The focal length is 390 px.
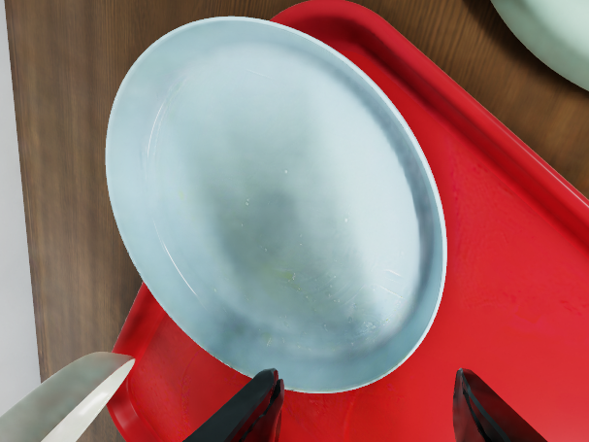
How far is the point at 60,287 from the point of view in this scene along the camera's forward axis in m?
0.42

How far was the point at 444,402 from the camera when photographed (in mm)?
184

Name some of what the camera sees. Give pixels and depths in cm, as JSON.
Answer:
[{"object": "white plate", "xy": [74, 395], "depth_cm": 20.2}, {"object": "light blue plate", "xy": [299, 257], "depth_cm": 20.5}]

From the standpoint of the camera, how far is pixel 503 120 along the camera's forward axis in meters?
0.14

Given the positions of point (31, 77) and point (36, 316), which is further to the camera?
point (36, 316)

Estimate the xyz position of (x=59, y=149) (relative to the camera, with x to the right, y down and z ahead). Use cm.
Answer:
(-18.2, -5.8, 34.9)

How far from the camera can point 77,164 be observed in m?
0.34

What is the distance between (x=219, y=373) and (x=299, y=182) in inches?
6.95

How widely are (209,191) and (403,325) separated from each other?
0.12 metres

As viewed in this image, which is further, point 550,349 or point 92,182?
point 92,182

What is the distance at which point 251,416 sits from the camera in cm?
7.5

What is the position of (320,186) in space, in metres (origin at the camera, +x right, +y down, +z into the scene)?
(0.014, -0.016, 0.182)

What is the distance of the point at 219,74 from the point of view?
0.19 meters

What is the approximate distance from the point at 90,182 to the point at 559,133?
325 mm

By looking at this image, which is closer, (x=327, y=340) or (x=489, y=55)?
(x=489, y=55)

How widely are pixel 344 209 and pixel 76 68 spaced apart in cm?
23.6

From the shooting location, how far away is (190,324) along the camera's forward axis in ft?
0.81

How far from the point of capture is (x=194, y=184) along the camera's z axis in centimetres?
22.4
